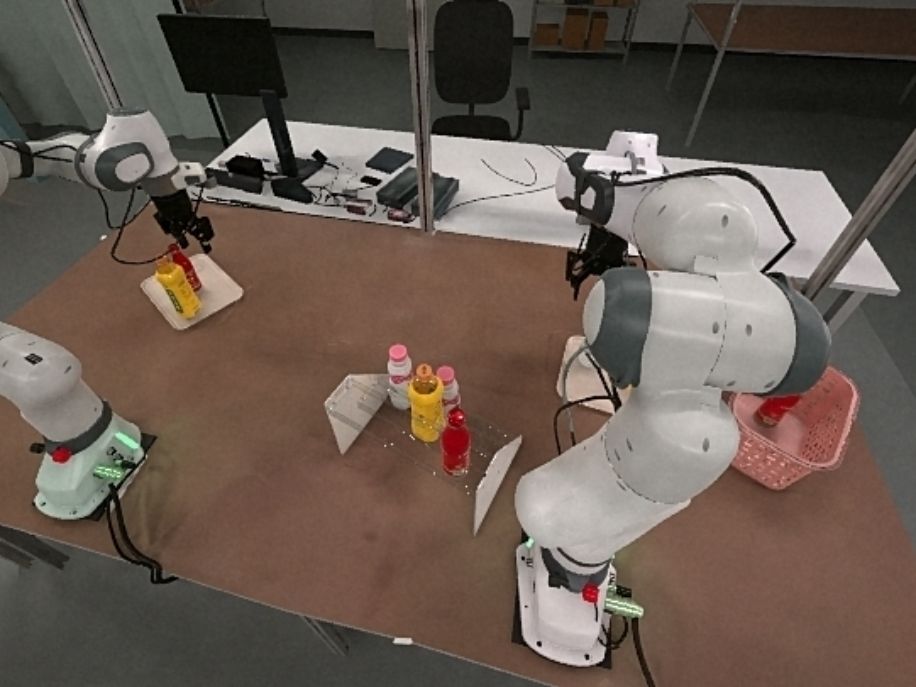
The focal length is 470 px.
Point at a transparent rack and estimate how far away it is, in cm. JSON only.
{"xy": [415, 435], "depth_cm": 92.1}
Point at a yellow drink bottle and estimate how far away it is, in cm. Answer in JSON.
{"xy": [422, 391], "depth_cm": 88.9}
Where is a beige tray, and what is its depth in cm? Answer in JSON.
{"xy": [222, 296], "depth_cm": 147.4}
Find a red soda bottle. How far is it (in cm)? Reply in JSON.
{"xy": [452, 437], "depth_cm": 76.0}
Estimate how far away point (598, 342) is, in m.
0.452
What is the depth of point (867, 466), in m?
1.043
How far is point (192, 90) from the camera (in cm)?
180.9
